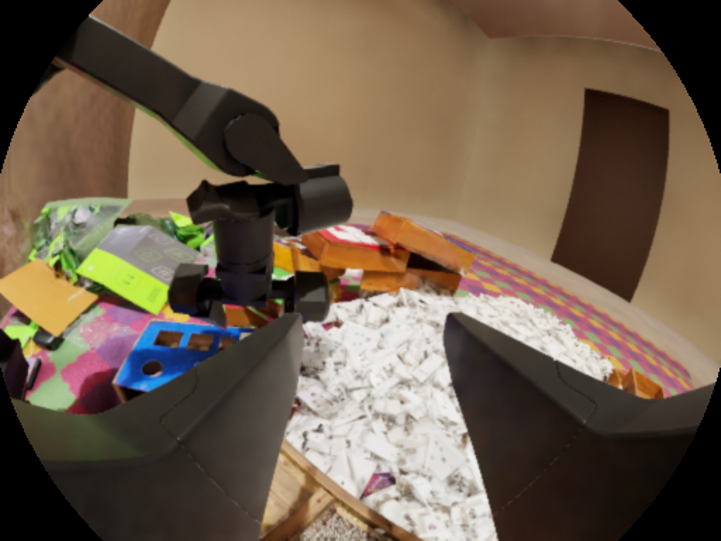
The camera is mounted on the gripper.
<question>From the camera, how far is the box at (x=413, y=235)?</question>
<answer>Depth: 47.3 centimetres.</answer>
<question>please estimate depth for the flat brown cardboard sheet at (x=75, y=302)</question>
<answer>It's roughly 29.3 centimetres from the lens.</answer>
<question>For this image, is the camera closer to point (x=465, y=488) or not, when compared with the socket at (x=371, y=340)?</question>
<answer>yes</answer>
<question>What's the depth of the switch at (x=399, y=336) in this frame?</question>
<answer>39.4 centimetres, roughly.</answer>
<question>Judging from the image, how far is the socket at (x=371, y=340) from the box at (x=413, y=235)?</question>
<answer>Best guess: 20.8 centimetres.</answer>
